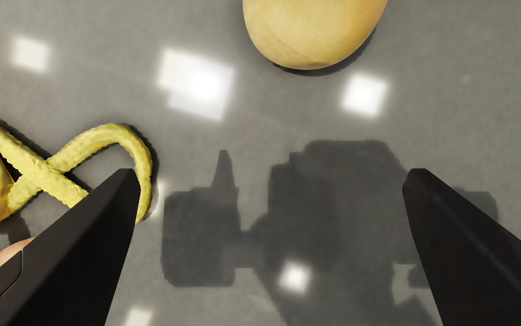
**Approach-axis distance from fingertips to the point at (385,254), please.**
1.5 inches.

**how far is the point at (321,322) away from the gripper tips**
6.2 inches.

**how far sideways is the point at (385,254) from the tool tip**
Right 3.1 inches.

**Tell me how far into the scene the point at (181,132) sits, measured from the camera.**
7.4 inches.

